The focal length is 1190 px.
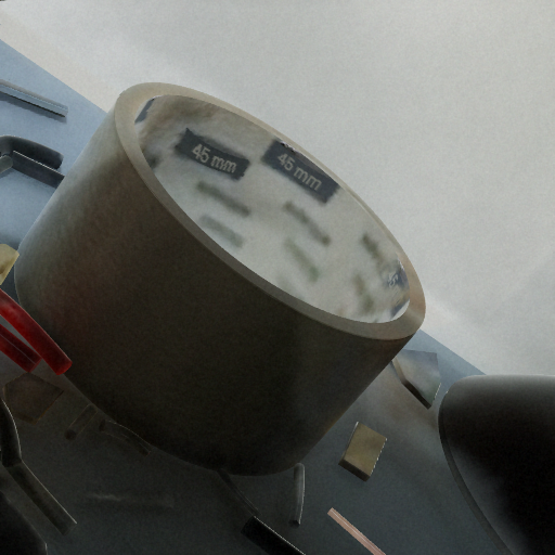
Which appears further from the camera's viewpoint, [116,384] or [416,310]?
[416,310]

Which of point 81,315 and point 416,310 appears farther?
point 416,310

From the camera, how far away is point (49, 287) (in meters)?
0.253

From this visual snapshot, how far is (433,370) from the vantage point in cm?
35.8

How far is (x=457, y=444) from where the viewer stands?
0.328 m

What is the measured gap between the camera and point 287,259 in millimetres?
314

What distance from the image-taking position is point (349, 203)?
0.303 meters

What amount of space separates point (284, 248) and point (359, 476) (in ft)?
0.207

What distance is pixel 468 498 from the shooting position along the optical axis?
316 millimetres

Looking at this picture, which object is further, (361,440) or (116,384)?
(361,440)

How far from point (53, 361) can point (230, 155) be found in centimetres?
8.8

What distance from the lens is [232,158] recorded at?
0.306m

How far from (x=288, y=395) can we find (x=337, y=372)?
1.1 centimetres

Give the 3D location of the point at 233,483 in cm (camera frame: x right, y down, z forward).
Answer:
(-0.9, 4.5, 25.6)

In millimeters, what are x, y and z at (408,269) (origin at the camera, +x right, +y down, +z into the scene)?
(32, -2, 289)

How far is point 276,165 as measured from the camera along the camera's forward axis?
30.7cm

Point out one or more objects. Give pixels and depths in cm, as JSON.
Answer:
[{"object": "grey scrap", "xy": [415, 377], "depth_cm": 35.0}, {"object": "brown packing tape roll", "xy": [242, 289], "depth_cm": 23.3}, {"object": "red wire", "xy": [62, 362], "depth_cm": 23.9}]

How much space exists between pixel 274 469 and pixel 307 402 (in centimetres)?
2.4
